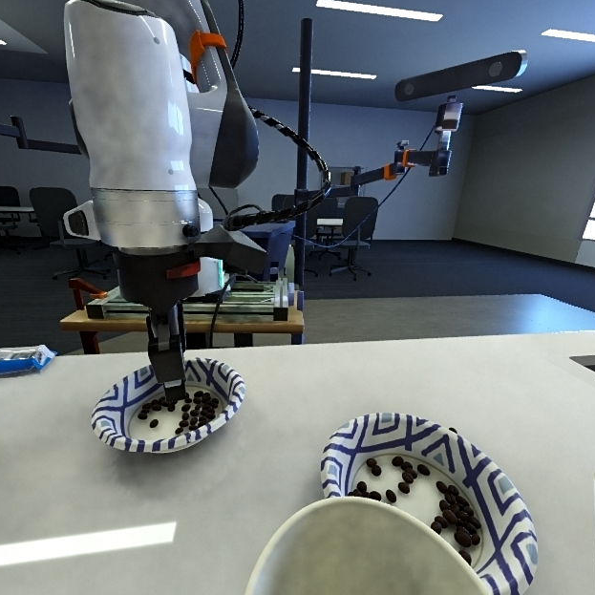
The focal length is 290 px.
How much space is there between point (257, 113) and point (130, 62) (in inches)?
8.97

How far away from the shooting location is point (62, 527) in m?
0.218

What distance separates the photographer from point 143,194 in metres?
0.230

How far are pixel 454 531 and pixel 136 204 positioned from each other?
1.167 ft

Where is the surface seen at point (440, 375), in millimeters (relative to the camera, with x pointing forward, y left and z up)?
(426, -207, -114)

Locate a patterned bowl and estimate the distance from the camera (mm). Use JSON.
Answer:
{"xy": [124, 397], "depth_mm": 323}

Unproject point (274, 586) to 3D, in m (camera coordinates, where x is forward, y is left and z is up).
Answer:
(0.116, 0.009, -0.115)

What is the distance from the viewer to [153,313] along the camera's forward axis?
273mm

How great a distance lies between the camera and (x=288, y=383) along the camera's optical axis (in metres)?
0.396

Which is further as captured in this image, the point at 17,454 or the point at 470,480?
the point at 17,454

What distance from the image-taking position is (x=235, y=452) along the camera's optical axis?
288 millimetres

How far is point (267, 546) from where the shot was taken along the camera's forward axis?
112 mm

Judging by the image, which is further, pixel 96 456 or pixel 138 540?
pixel 96 456

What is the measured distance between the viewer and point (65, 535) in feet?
0.699

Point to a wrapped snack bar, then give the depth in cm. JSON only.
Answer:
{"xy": [31, 358], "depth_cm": 39.9}

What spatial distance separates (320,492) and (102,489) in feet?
0.611

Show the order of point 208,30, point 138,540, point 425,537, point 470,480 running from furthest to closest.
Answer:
point 208,30 > point 470,480 > point 138,540 > point 425,537

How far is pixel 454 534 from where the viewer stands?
0.220 meters

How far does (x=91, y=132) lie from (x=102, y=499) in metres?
0.291
